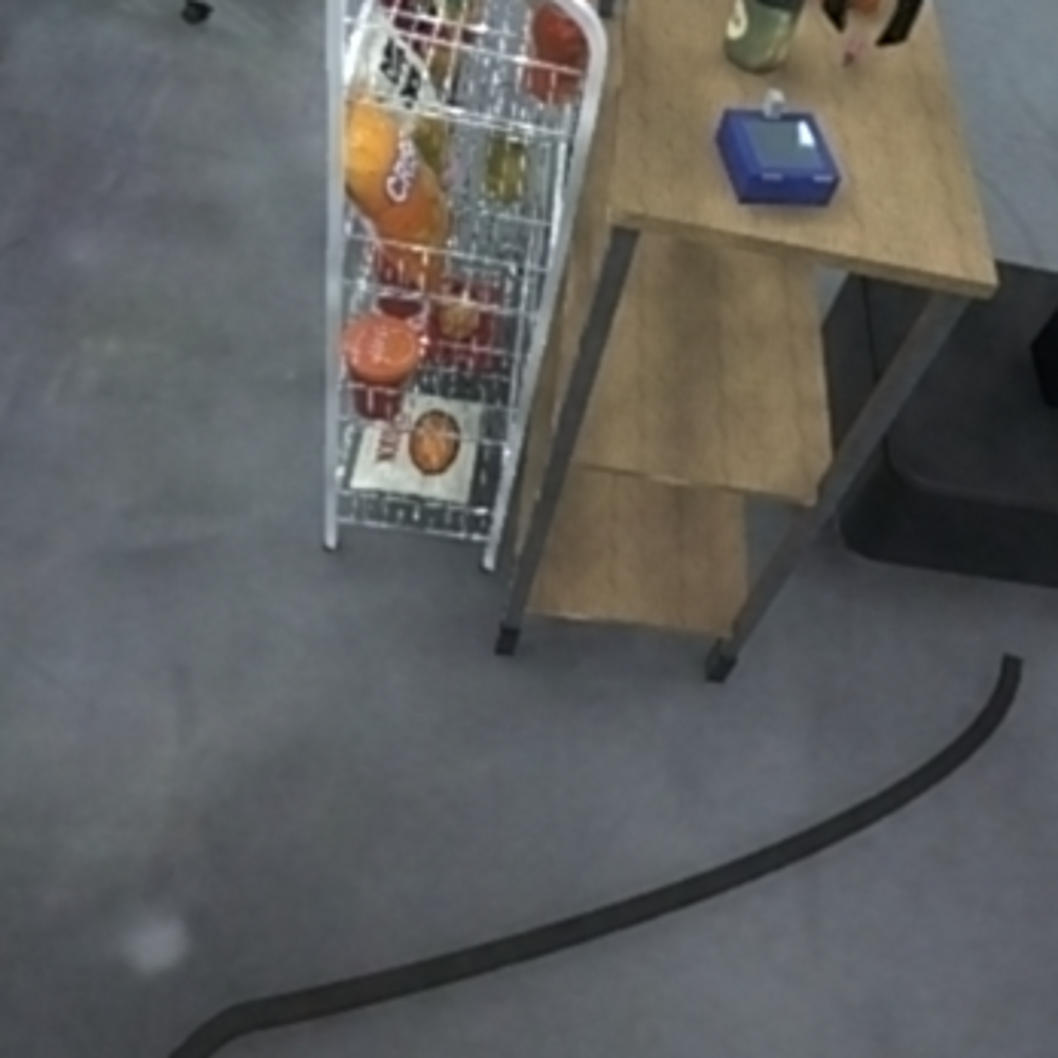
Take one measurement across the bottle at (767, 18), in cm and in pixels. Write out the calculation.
Actual size ≈ 6.6 cm
Edges: (734, 8), (795, 28)
Size in the image = √((795 - 734)² + (28 - 8)²) = 64 px
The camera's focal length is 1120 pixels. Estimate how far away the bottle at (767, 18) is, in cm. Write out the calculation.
Distance from the camera = focal length · actual size / size in the image = 1120 · 6.6 / 64 = 115.5 cm
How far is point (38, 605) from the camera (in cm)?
159.1
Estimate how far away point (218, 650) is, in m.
1.614
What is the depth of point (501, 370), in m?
2.058
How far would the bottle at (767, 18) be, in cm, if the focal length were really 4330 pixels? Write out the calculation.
Distance from the camera = focal length · actual size / size in the image = 4330 · 6.6 / 64 = 446.5 cm
